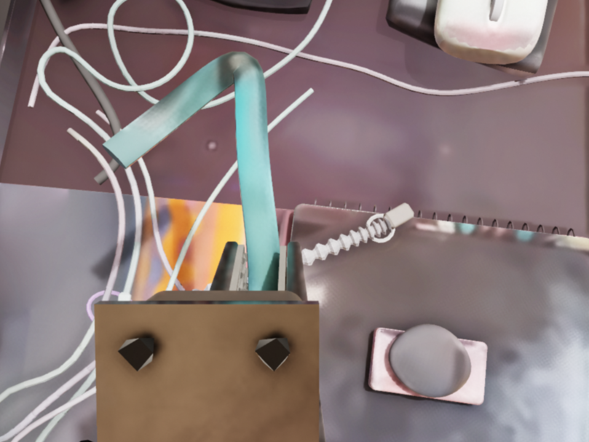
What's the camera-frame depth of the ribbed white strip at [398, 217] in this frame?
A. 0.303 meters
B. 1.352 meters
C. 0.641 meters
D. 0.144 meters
A
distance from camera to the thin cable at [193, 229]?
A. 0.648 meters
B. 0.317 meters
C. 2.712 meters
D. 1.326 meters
B
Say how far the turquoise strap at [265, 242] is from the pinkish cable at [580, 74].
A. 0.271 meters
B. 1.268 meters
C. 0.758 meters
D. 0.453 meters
A
